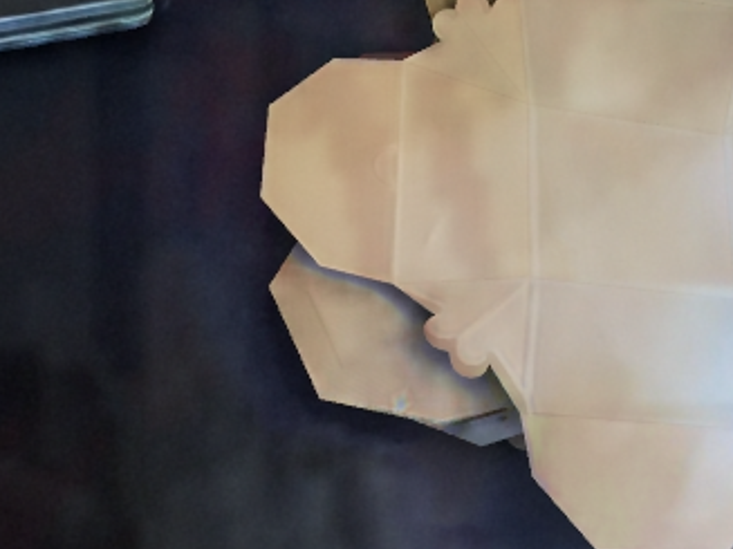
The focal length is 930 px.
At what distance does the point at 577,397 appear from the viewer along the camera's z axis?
0.425 m

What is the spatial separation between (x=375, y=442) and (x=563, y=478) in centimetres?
9.4

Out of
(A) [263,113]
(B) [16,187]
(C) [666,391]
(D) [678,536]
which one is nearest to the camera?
(D) [678,536]

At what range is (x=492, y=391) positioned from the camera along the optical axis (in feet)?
1.427

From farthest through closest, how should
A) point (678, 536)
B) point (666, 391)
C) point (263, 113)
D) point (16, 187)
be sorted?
point (263, 113) → point (16, 187) → point (666, 391) → point (678, 536)

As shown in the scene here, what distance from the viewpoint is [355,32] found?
529mm

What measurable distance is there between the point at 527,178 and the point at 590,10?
10.6 centimetres

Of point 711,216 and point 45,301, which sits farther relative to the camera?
point 711,216

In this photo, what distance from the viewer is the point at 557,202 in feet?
1.540

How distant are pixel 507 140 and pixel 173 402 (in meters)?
0.207

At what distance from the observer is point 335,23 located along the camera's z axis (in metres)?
0.529

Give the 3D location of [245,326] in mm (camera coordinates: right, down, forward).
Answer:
(-57, 25, 461)

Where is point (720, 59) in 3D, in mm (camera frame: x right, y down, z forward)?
(198, -121, 505)

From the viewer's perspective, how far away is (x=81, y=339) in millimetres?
448

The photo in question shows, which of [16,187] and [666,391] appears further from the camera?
[16,187]

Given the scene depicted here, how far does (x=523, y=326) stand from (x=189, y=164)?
0.613 feet

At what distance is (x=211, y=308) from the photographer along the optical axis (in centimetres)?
46.2

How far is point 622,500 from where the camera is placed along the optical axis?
0.408 m

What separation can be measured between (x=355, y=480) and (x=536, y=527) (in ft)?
0.300

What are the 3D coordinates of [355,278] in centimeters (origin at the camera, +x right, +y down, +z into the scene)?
(-0.5, 0.2, 44.5)

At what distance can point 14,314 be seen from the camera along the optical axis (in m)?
0.448

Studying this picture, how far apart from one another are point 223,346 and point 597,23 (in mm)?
261

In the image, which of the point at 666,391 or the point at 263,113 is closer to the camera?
the point at 666,391
